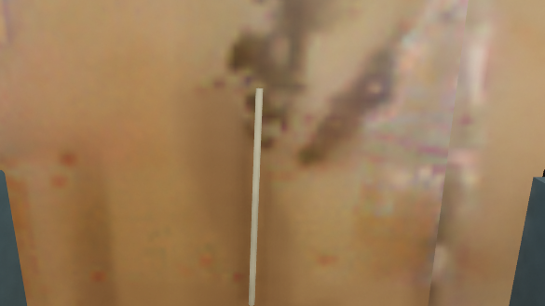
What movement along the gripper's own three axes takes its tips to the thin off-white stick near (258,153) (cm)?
left by 0.4, up by 0.6, forward by 4.0
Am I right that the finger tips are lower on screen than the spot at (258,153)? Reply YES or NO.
YES
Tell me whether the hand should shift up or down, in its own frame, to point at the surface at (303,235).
down
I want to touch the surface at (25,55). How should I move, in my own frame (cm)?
left by 6.1, up by 3.0, forward by 4.4
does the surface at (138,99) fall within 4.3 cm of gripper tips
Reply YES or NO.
NO
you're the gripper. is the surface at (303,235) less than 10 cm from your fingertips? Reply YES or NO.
YES
